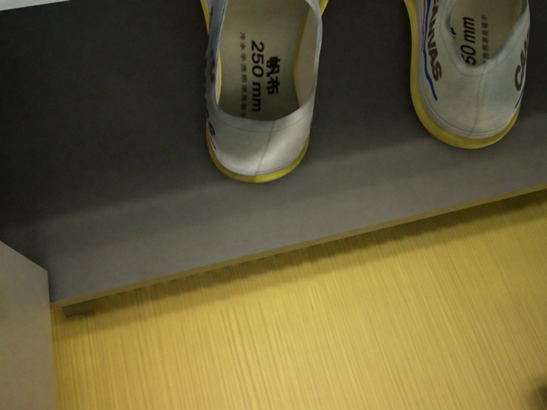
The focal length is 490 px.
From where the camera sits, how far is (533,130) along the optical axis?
34.2 cm

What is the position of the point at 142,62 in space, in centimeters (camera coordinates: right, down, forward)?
(-9.1, -9.9, 34.1)

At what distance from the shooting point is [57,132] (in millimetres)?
318

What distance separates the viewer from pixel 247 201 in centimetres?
30.9

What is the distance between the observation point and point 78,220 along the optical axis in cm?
29.7

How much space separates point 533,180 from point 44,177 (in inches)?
12.52

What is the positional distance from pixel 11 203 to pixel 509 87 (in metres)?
0.311

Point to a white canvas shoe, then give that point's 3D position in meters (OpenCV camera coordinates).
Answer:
(273, 127), at (0.000, -0.042, 0.269)

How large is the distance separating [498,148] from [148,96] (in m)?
0.241

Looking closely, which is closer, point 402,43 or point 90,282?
point 90,282

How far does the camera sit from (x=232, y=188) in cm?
31.1

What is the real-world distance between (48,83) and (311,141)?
0.596 feet

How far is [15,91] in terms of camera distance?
0.326m

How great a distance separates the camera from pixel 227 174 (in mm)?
310

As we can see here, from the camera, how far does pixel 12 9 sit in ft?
1.150

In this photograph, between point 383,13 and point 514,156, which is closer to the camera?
point 514,156

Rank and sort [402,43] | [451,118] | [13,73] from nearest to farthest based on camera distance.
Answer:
[451,118] < [13,73] < [402,43]

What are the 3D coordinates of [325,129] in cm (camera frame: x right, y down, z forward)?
(3.5, -5.1, 33.1)
